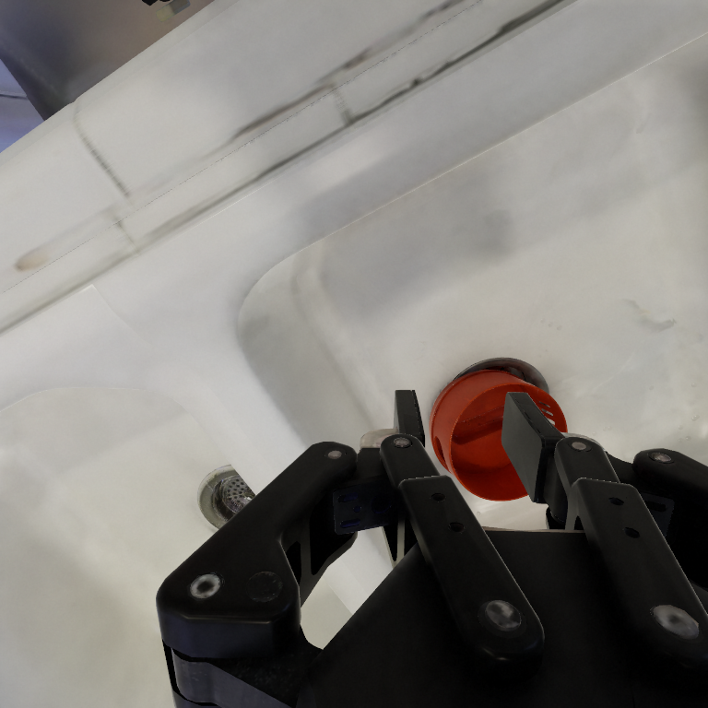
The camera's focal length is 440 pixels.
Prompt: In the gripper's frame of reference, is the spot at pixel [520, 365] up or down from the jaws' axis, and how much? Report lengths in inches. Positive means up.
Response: -3.2

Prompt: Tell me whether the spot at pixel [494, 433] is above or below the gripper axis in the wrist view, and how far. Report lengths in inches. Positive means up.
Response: -6.2

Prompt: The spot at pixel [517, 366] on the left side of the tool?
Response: No

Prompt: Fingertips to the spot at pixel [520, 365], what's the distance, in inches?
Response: 12.6

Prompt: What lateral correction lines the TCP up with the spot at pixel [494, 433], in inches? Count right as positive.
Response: 3.8

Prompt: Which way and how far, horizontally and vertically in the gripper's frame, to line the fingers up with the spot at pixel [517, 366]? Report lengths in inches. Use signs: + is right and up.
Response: [4.6, -3.3]

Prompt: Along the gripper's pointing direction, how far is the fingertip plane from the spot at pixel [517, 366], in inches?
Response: 11.3

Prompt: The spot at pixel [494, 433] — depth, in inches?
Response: 18.7

